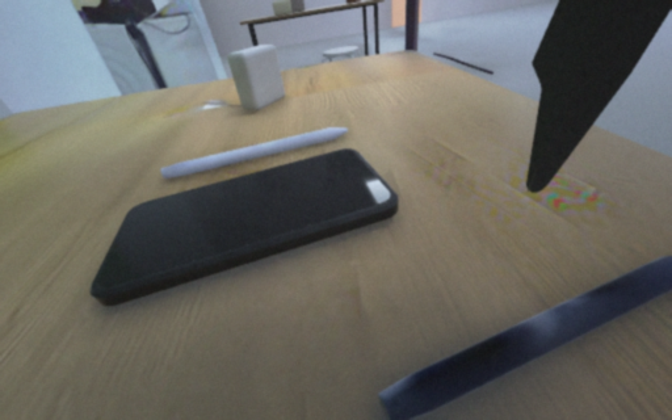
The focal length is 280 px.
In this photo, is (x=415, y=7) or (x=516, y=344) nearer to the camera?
(x=516, y=344)

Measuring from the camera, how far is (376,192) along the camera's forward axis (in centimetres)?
16.3

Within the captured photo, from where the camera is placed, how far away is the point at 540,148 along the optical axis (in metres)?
0.079

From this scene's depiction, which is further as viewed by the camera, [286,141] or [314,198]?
[286,141]

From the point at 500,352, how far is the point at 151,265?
152 mm

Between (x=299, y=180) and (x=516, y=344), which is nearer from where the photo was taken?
(x=516, y=344)

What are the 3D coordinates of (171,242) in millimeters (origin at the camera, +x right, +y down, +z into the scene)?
(-88, 17, 152)

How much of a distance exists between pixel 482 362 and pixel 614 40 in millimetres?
91

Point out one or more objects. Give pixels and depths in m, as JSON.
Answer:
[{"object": "white charger", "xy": [253, 64], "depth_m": 0.334}, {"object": "white pen", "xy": [194, 166], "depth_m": 0.236}, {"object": "dark blue pen", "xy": [534, 331], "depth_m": 0.093}, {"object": "black phone", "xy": [344, 180], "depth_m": 0.177}]

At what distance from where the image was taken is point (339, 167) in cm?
19.2

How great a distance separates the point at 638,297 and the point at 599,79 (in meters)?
0.081

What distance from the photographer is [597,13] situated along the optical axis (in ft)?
0.200

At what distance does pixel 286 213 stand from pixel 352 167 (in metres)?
0.058

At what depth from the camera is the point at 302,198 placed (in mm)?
168

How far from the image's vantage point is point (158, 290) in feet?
0.449

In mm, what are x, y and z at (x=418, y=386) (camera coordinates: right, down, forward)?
(24, 53, 84)

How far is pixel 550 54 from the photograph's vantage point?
0.231 feet

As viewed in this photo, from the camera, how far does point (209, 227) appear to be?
0.158m
